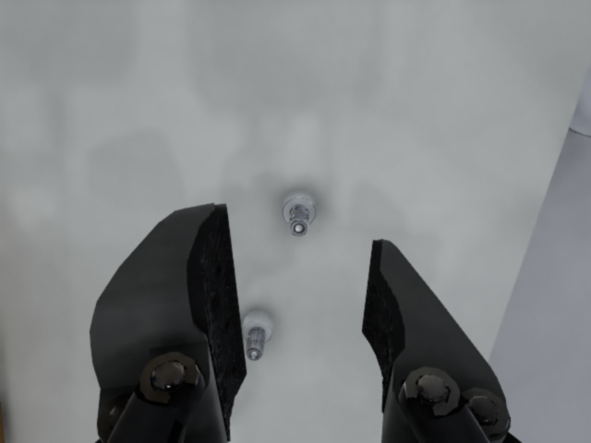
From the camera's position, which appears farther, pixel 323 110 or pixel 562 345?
pixel 562 345

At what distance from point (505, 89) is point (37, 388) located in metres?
0.242

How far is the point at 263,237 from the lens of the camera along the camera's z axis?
19.9cm

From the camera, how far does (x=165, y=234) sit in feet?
0.300

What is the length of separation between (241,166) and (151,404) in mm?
126

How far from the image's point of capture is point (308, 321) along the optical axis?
0.215 metres

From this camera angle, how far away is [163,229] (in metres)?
0.093

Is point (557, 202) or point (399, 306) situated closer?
point (399, 306)

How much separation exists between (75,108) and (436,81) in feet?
0.429

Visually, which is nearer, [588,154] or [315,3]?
[315,3]

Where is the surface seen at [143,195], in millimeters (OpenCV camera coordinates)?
(-60, -10, 192)

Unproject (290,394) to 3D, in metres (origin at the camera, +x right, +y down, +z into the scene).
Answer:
(-0.002, 0.082, 0.232)

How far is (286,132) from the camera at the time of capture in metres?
0.181

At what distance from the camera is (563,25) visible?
0.165m

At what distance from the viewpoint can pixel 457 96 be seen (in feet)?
0.574

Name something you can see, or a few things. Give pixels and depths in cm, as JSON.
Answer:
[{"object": "small metal fastener", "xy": [305, 204], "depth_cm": 18.4}]

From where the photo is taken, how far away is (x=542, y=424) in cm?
112.8

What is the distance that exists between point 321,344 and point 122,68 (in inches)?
5.52
